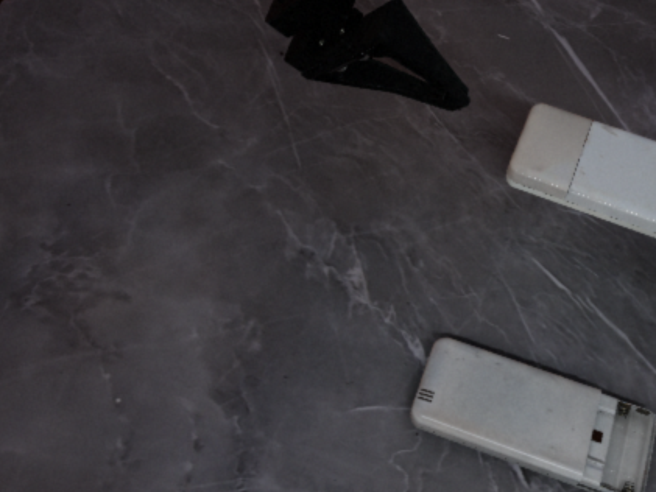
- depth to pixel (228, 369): 42.4 cm
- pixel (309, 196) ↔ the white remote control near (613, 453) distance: 24.0 cm
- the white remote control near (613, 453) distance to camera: 38.2 cm
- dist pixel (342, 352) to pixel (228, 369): 6.7 cm
